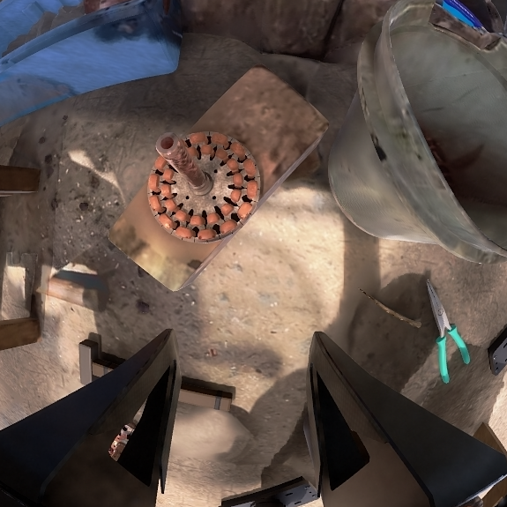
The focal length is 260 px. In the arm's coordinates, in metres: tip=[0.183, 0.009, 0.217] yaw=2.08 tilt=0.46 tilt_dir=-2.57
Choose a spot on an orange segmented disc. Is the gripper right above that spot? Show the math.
Orange segmented disc: at (206, 168)
Where the gripper would land: (251, 276)
Offset right in the picture ≈ -0.048 m
Offset up in the picture ≈ 0.122 m
Picture right, in the arm's axes = (cos(yaw), sin(yaw)) = (cos(2.08), sin(2.08)) = (-0.487, 0.873)
Picture up, in the arm's axes = (-sin(yaw), cos(yaw)) = (-0.873, -0.487)
Move = offset right × picture right + offset up × picture up = -0.048 × (-0.487, 0.873) + 0.122 × (-0.873, -0.487) = (-0.083, -0.101) m
New position = tip + move = (0.183, 0.009) + (-0.083, -0.101) = (0.100, -0.092) m
Distance to move = √((-0.083)² + (-0.101)²) = 0.131 m
Lined up (within 0.02 m)? 0.131 ≥ 0.02, so no
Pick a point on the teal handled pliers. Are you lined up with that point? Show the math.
Teal handled pliers: at (442, 324)
Where the gripper would land: (251, 276)
Offset right in the picture ≈ 0.315 m
Offset up in the picture ≈ -0.081 m
Picture right, in the arm's axes = (cos(yaw), sin(yaw)) = (cos(2.08), sin(2.08)) = (-0.487, 0.873)
Picture up, in the arm's axes = (-sin(yaw), cos(yaw)) = (-0.873, -0.487)
Move = offset right × picture right + offset up × picture up = 0.315 × (-0.487, 0.873) + (-0.081) × (-0.873, -0.487) = (-0.083, 0.314) m
New position = tip + move = (0.183, 0.009) + (-0.083, 0.314) = (0.100, 0.323) m
Distance to move = √((-0.083)² + 0.314²) = 0.325 m
Lined up (within 0.02 m)? 0.325 ≥ 0.02, so no
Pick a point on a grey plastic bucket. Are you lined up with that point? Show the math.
Grey plastic bucket: at (430, 119)
Where the gripper would land: (251, 276)
Offset right in the picture ≈ 0.259 m
Offset up in the picture ≈ 0.230 m
Picture right, in the arm's axes = (cos(yaw), sin(yaw)) = (cos(2.08), sin(2.08)) = (-0.487, 0.873)
Picture up, in the arm's axes = (-sin(yaw), cos(yaw)) = (-0.873, -0.487)
Move = offset right × picture right + offset up × picture up = 0.259 × (-0.487, 0.873) + 0.230 × (-0.873, -0.487) = (-0.327, 0.114) m
New position = tip + move = (0.183, 0.009) + (-0.327, 0.114) = (-0.144, 0.123) m
Distance to move = √((-0.327)² + 0.114²) = 0.346 m
Lined up (within 0.02 m)? 0.346 ≥ 0.02, so no
